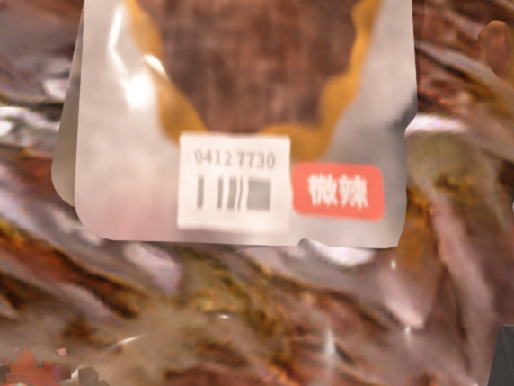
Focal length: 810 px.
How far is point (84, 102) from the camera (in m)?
0.176
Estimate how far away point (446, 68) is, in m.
0.191
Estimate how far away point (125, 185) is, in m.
0.172
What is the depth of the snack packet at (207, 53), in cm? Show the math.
True size ≈ 7.6 cm
Edges: (82, 50), (414, 58)
Size in the image = sqrt((414 - 82)^2 + (58 - 50)^2) = 332 px
Distance = focal length * true size / size in the image = 810 * 7.6 / 332 = 18.5 cm
